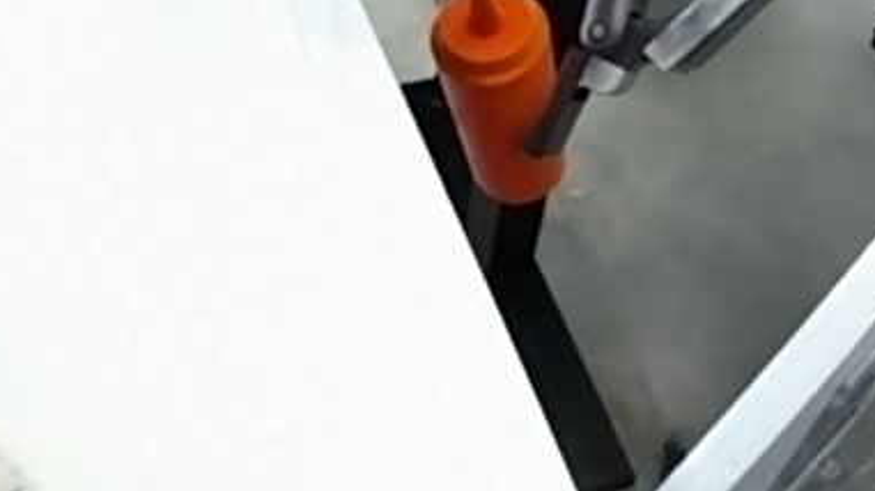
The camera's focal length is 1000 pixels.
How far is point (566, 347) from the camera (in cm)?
104.5
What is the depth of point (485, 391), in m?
0.177
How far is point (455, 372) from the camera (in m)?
0.179
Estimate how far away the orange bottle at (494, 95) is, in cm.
30.1
